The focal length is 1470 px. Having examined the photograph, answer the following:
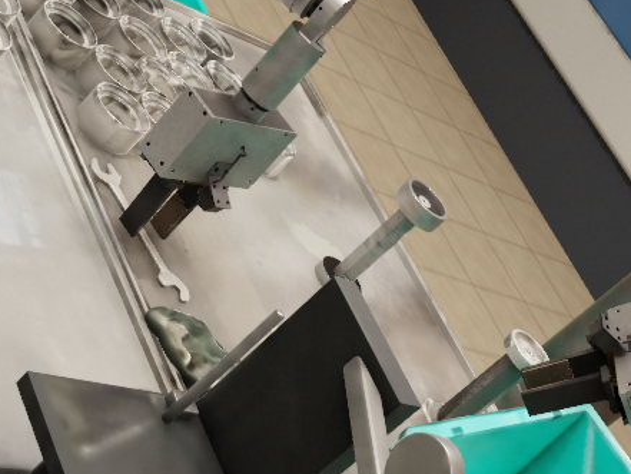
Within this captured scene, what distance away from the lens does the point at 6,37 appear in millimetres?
1539

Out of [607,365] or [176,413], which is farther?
[607,365]

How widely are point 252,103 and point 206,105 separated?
7.7 cm

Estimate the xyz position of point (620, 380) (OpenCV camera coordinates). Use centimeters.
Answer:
(27.3, 12.8, 132.3)

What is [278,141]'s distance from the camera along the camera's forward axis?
150.5 cm

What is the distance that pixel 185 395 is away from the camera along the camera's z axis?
1.17 meters

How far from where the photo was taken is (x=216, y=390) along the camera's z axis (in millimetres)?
1212

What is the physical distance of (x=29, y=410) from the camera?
1087 millimetres

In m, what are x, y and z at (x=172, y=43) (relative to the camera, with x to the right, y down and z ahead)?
(-0.177, -0.239, 1.827)

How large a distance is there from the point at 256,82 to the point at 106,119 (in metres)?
0.23

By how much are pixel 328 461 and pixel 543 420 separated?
53.4 cm

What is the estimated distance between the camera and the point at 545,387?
1.37 meters

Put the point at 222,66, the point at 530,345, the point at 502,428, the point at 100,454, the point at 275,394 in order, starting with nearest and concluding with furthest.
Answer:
the point at 100,454 < the point at 275,394 < the point at 502,428 < the point at 530,345 < the point at 222,66

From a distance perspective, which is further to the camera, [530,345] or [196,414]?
[530,345]

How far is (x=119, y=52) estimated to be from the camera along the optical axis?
67.02 inches

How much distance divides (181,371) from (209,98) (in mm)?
264

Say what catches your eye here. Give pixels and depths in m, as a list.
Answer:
- silver open-end wrench [176, 282]: 1.512 m

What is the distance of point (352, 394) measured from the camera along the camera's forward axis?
3.613 ft
